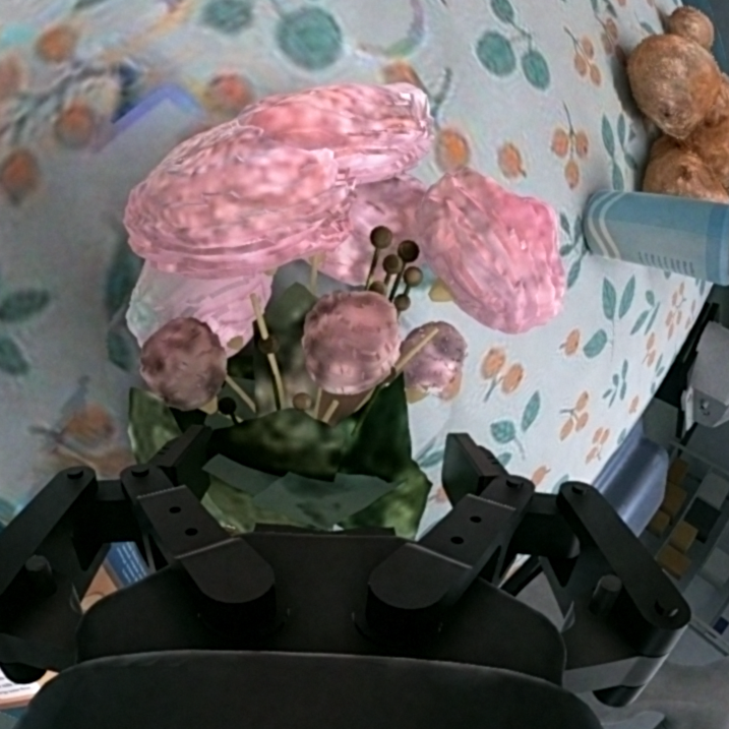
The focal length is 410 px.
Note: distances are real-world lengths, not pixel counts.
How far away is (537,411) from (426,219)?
26.2cm

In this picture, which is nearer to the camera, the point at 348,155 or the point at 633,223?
the point at 348,155

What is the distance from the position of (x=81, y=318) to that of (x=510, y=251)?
6.59 inches

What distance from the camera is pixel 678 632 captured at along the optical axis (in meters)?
0.047

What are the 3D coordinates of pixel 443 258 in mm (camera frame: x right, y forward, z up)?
(22, 111, 29)

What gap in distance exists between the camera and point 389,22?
0.541 ft

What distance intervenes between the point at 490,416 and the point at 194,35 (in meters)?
0.299

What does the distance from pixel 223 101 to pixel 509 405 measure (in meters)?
0.276

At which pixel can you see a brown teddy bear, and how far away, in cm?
(703, 99), 20.6 cm

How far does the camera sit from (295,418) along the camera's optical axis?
12.6 cm

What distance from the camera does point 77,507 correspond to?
0.258ft

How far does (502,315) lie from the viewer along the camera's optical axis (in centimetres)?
11.4

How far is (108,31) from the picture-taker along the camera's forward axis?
10.9 centimetres

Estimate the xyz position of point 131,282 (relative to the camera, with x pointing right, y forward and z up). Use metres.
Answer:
(-0.099, 0.155, 0.036)

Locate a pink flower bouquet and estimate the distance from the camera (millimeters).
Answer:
(314, 147), 88 millimeters

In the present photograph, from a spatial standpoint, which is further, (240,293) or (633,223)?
(633,223)

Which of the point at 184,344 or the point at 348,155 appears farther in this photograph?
the point at 184,344

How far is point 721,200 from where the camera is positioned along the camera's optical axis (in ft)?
0.795

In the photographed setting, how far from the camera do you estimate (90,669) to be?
0.023m
